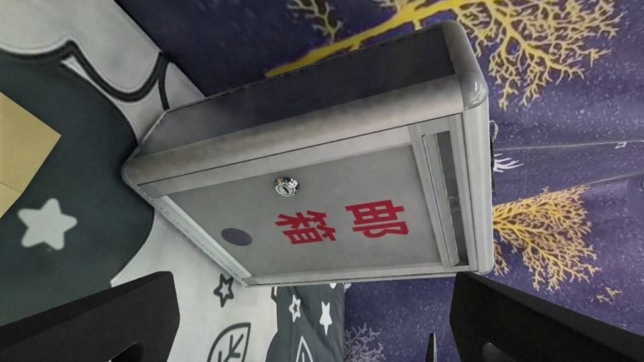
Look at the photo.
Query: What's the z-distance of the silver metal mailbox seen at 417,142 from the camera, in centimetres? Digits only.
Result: 20.1
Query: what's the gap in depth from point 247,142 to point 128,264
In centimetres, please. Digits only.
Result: 4.8
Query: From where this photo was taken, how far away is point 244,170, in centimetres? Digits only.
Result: 23.9
